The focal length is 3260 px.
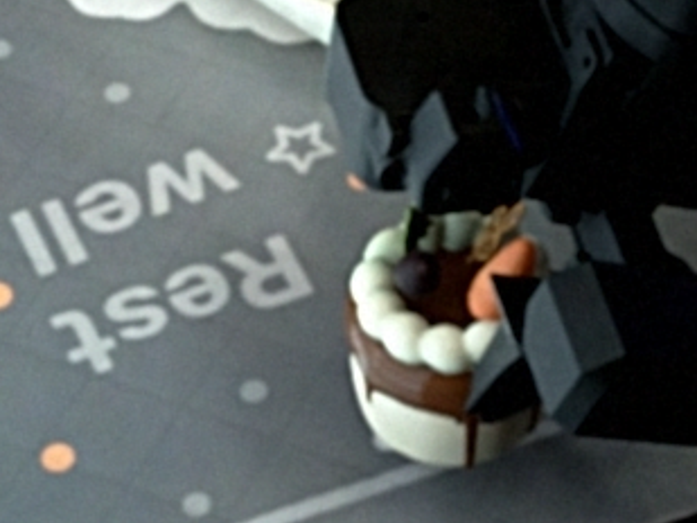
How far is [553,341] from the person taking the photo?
861 millimetres

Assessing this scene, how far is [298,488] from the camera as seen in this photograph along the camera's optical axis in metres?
1.009

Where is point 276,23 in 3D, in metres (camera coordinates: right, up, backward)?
(-0.025, 0.083, -1.135)

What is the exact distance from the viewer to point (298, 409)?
1.028 m

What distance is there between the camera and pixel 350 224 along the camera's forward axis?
3.531 ft

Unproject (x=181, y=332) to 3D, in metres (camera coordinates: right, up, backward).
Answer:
(-0.054, -0.023, -1.049)

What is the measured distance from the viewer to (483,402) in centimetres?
93.9

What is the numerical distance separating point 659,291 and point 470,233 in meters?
0.105

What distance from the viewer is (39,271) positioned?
106.6 centimetres

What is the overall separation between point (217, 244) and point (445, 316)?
0.143 m

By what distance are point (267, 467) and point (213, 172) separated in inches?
4.87

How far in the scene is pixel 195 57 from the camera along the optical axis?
3.694ft

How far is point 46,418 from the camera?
1.028 metres

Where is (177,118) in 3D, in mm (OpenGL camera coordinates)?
(-58, 48, -1108)

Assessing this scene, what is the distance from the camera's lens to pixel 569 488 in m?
1.006
